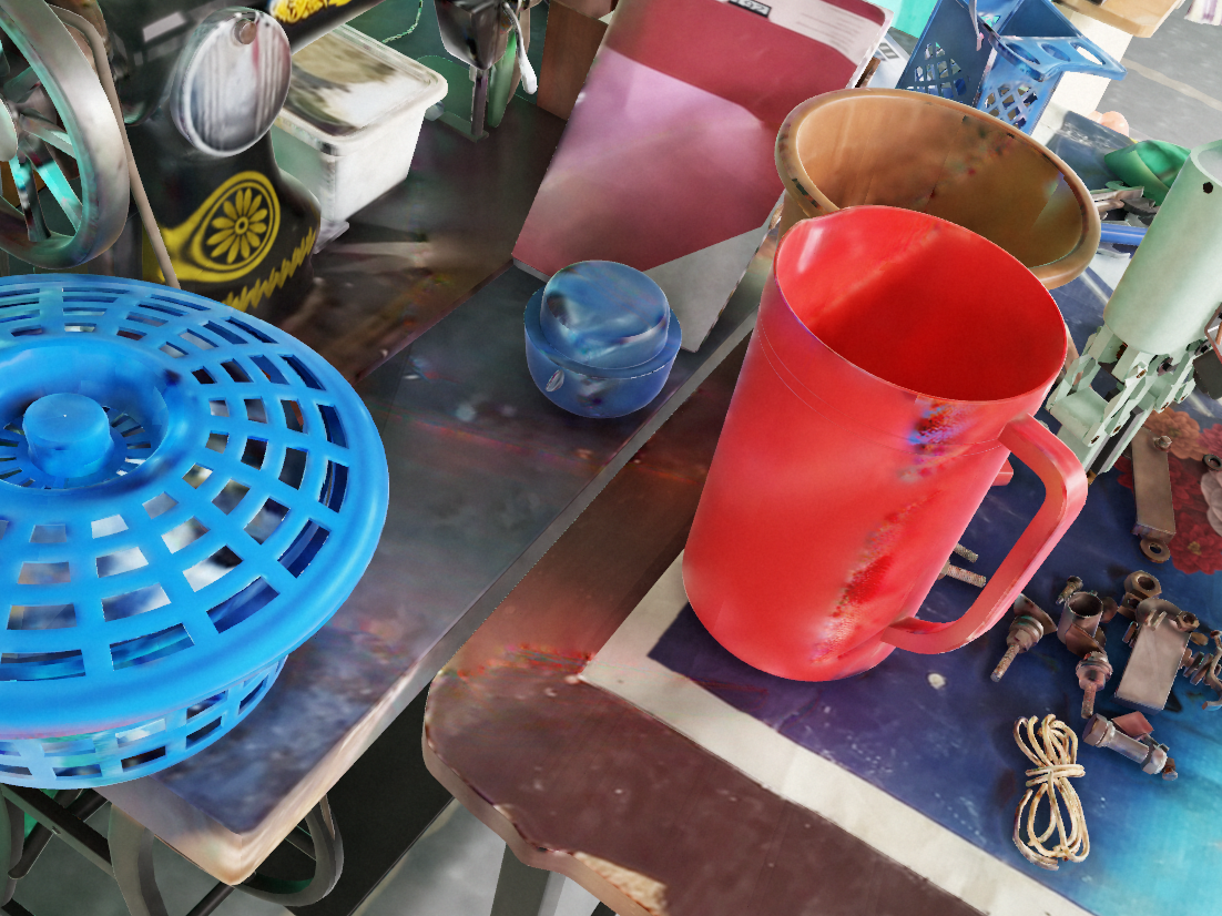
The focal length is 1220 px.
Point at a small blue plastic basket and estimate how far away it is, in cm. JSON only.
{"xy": [1050, 40], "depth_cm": 85.6}
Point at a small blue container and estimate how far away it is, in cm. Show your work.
Position in the image: (600, 307)
Edge pixels: (603, 260), (603, 417)
Span in the image = 417 - 260 = 157 px
True span ≈ 8.6 cm
Distance from the camera = focal length * true span / span in the image = 1220 * 8.6 / 157 = 66.8 cm
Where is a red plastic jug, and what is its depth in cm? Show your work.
Position in the image: (929, 308)
Edge pixels: (838, 679), (973, 232)
Span in the image = sqrt((973 - 838)^2 + (679 - 232)^2) = 467 px
True span ≈ 21.1 cm
Distance from the camera = focal length * true span / span in the image = 1220 * 21.1 / 467 = 55.1 cm
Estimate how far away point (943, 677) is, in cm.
60.7
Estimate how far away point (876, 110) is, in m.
0.698
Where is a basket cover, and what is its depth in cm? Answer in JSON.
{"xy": [82, 476], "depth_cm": 43.0}
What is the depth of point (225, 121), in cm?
57.0
